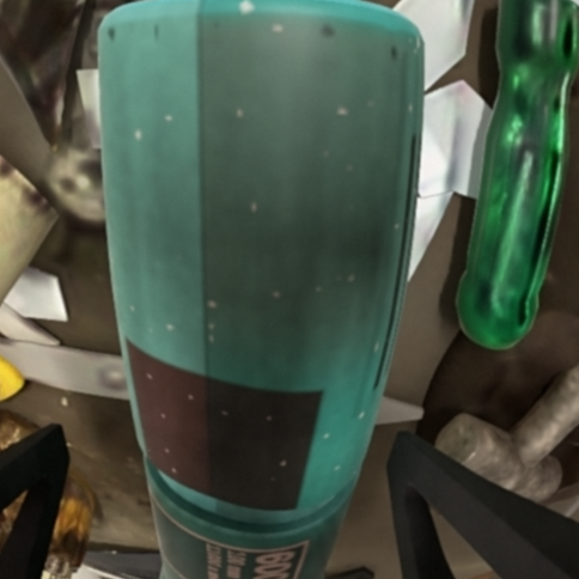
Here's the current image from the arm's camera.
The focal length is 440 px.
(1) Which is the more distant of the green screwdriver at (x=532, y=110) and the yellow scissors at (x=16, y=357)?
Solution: yellow scissors
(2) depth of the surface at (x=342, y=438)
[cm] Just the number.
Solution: 8.0
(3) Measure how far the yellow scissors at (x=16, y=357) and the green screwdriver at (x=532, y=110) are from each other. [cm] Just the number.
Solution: 19.4
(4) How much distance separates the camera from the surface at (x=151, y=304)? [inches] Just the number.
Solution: 2.6
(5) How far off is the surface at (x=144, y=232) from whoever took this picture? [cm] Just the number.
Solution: 6.0
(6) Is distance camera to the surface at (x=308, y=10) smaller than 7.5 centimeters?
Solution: Yep
